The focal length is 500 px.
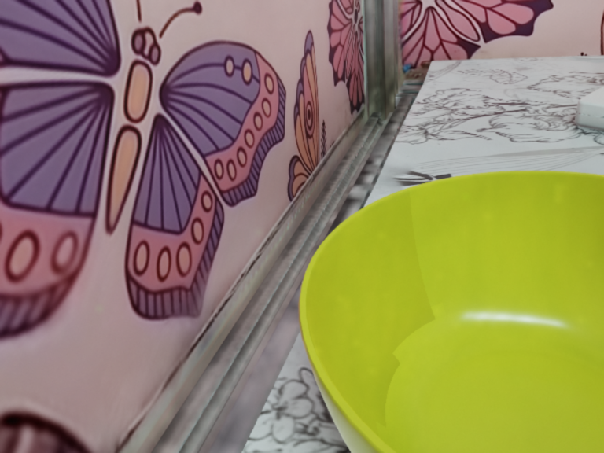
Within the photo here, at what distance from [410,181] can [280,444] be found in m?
0.170

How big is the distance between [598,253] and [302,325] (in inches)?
3.89

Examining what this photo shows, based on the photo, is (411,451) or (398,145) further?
(398,145)

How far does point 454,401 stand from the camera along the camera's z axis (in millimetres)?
134

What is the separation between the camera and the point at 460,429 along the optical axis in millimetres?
127

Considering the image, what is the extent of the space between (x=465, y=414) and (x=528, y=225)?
6.0cm

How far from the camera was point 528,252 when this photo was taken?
0.153 metres

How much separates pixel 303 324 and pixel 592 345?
9.6 centimetres

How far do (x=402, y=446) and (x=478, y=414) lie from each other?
0.077ft

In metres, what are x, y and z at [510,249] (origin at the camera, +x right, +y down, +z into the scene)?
(0.064, 0.007, 0.154)

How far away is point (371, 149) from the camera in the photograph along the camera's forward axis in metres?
0.461

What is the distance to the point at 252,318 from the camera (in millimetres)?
268

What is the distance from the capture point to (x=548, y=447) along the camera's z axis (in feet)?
0.392

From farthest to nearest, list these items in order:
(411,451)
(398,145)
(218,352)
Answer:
1. (398,145)
2. (218,352)
3. (411,451)

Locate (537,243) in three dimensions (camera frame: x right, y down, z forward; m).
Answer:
(0.072, 0.005, 0.152)

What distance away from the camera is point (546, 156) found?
0.277 m

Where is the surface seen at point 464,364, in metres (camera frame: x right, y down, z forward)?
(0.047, 0.040, 0.145)

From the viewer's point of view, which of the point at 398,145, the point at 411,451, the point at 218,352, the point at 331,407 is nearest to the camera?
the point at 331,407

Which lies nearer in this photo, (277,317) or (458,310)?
(458,310)

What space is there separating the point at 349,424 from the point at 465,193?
0.303ft

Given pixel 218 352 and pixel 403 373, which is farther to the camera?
pixel 218 352

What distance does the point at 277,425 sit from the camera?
0.141 meters

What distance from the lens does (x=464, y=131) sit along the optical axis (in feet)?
1.061
